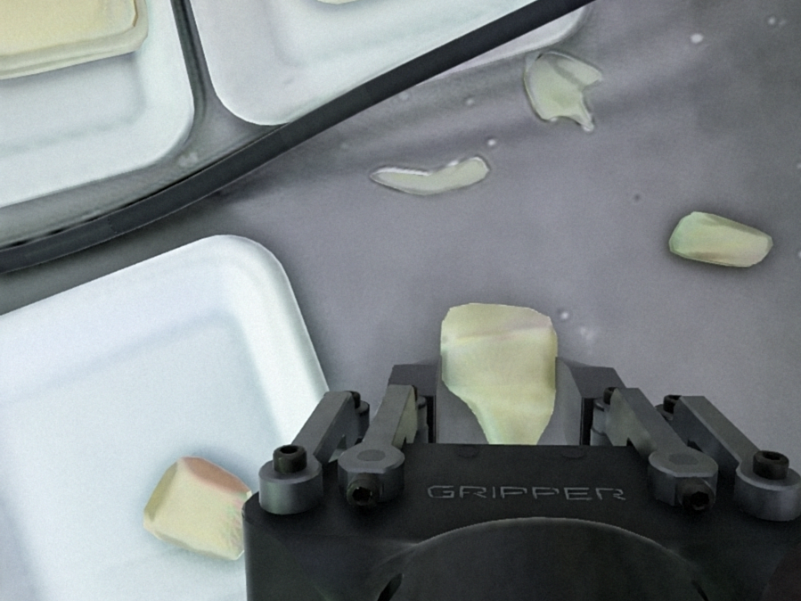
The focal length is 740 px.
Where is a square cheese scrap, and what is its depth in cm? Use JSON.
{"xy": [215, 500], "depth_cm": 26.3}
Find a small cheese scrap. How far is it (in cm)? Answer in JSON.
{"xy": [683, 242], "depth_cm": 27.5}
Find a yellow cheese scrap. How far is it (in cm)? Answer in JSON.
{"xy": [514, 349], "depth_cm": 22.9}
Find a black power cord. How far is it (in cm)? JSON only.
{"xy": [479, 45], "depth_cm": 24.6}
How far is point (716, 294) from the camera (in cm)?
28.0
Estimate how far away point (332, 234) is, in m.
0.283
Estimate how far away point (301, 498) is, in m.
0.115
